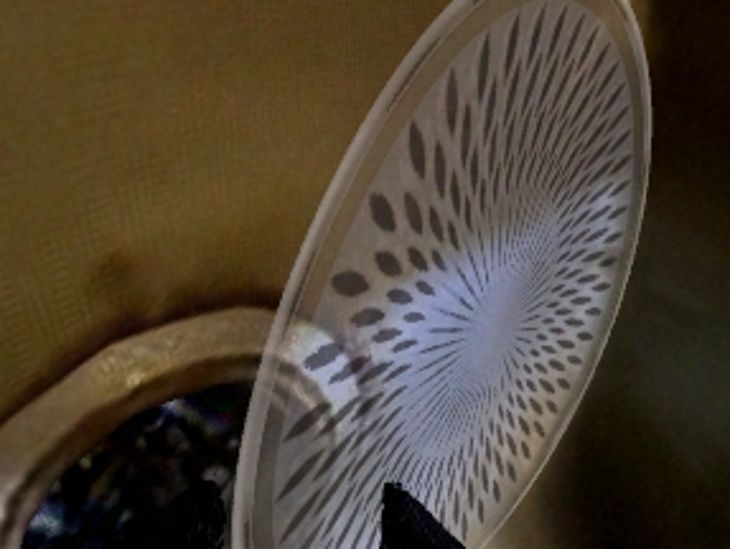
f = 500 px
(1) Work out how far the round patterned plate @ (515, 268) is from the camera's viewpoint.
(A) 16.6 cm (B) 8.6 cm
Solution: A
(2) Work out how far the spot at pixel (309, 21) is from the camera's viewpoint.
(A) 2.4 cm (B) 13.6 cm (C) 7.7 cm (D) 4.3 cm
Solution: C
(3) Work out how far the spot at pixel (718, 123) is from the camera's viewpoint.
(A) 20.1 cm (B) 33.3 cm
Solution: A
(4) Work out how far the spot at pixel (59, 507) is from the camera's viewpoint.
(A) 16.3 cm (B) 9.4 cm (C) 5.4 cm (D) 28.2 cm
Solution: B
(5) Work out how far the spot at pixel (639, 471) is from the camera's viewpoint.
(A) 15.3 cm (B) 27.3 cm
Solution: B
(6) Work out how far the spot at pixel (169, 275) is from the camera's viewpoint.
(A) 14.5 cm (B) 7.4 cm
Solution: B
